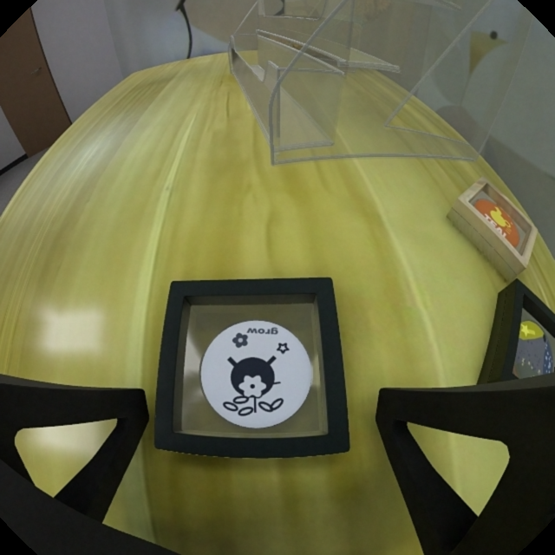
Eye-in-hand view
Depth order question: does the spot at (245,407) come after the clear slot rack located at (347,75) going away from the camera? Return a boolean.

False

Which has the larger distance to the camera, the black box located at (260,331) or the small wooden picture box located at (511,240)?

small wooden picture box

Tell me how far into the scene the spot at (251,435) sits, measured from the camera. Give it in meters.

0.077

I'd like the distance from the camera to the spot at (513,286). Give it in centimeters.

10.1

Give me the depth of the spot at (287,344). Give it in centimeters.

9.4

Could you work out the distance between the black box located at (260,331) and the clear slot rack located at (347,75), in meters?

0.153

